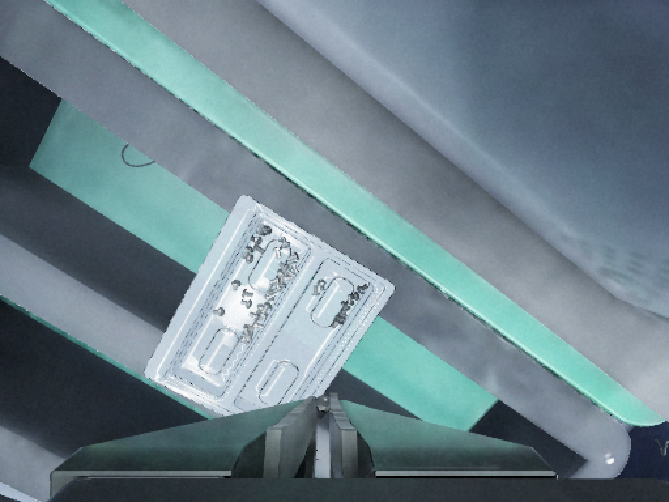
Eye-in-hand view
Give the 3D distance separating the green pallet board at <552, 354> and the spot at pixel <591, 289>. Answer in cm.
~5.7 cm

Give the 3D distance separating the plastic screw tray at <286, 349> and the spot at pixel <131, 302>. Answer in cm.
~11.8 cm

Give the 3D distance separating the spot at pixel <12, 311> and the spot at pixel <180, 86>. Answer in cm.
~31.2 cm

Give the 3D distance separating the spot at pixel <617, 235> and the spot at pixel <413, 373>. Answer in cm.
~26.1 cm

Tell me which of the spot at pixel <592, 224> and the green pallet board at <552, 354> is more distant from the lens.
the green pallet board at <552, 354>

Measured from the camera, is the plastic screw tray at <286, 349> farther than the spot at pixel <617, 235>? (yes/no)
yes

